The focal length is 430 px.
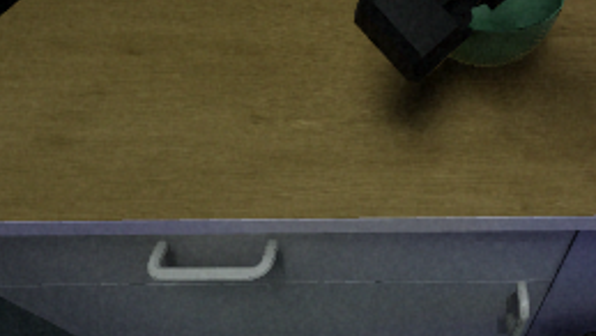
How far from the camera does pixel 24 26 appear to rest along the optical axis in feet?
1.935

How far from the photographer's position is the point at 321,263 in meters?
0.461

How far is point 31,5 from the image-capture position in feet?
2.029

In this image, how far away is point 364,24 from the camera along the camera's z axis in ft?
0.818

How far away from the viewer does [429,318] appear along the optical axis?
558 millimetres

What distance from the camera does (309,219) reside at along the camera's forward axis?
342 mm

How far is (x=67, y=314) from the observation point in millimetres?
675
